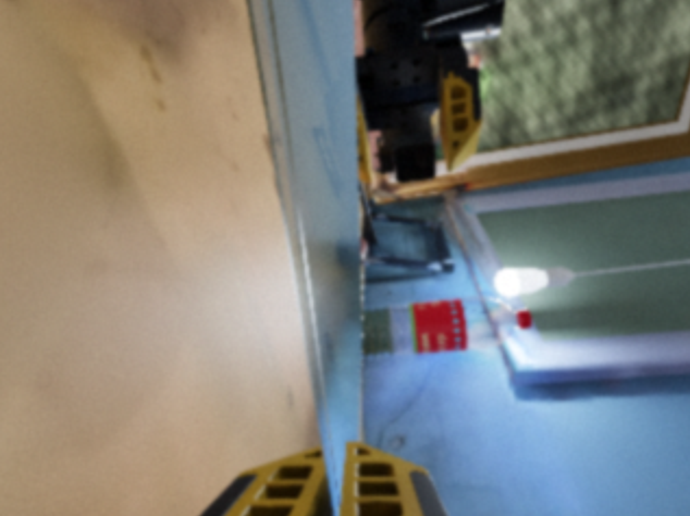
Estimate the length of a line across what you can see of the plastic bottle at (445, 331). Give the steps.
Physical size ≈ 7.7 cm
Endpoints: (442, 300), (447, 352)
Size in the image = sqrt((447 - 442)^2 + (352 - 300)^2) = 52 px
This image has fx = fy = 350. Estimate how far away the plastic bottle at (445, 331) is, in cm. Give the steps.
Distance from the camera = focal length * physical size / size in the image = 350 * 7.7 / 52 = 51.8 cm
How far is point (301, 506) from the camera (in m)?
0.09
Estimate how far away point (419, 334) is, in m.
0.51
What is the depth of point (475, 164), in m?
1.18
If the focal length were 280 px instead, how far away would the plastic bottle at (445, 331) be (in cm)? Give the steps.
Distance from the camera = focal length * physical size / size in the image = 280 * 7.7 / 52 = 41.5 cm
